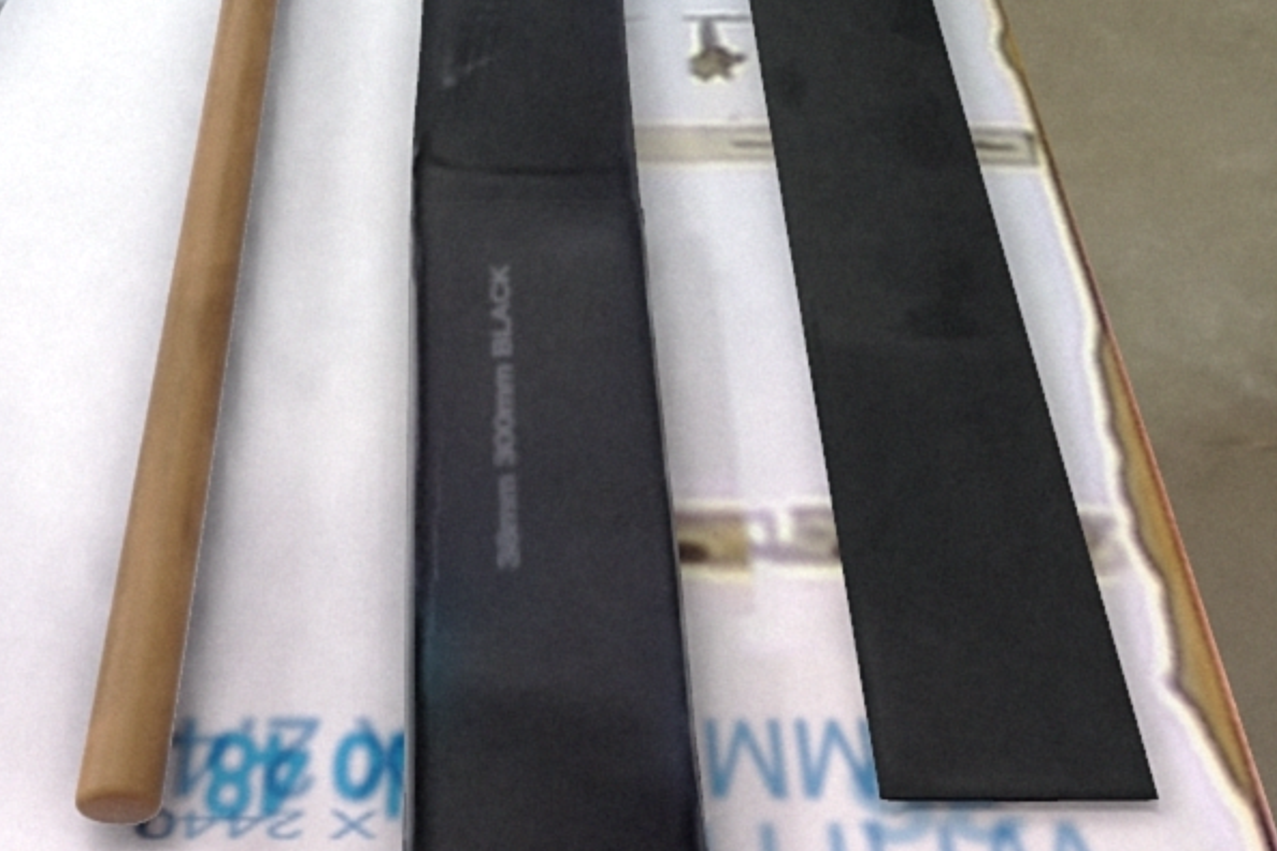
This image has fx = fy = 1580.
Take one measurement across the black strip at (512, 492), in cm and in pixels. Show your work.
Physical span ≈ 3.9 cm
Edge pixels: (406, 495), (672, 489)
Span in pixels = √((672 − 406)² + (495 − 489)²) = 266 px
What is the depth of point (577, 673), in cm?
21.3
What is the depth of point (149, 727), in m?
0.207
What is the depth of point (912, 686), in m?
0.219
